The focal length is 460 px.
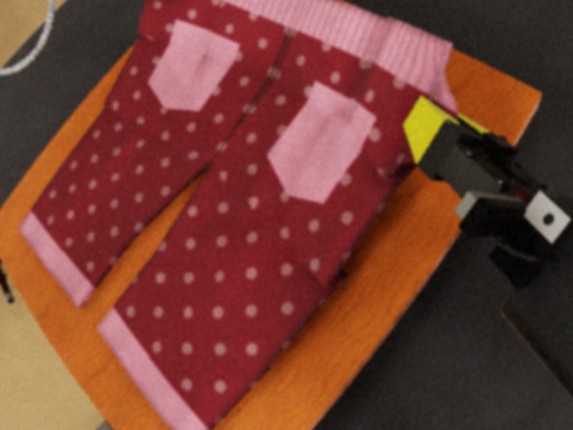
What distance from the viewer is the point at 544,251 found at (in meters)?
0.14

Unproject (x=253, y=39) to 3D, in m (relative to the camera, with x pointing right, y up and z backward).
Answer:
(-0.028, 0.140, -0.351)

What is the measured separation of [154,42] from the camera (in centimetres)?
39.0

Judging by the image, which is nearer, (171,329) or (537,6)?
(171,329)

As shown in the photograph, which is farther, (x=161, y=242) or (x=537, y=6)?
(x=537, y=6)

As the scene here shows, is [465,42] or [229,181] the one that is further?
[465,42]

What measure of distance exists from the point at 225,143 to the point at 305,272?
122 mm

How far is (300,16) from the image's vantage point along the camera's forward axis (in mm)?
326

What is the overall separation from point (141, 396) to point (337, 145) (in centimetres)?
22.8

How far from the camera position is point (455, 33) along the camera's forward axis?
16.33 inches

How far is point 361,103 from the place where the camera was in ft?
0.95

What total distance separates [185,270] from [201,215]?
0.04m

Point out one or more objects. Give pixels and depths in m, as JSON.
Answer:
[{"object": "short trousers", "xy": [300, 183], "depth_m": 0.313}, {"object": "board", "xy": [377, 258], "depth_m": 0.295}]

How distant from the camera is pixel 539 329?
0.15 meters

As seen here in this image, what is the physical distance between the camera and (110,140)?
0.39 meters

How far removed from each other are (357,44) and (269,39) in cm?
8.3

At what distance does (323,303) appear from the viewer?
0.28m

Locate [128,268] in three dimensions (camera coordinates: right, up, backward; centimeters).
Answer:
(-12.4, -4.4, -35.0)
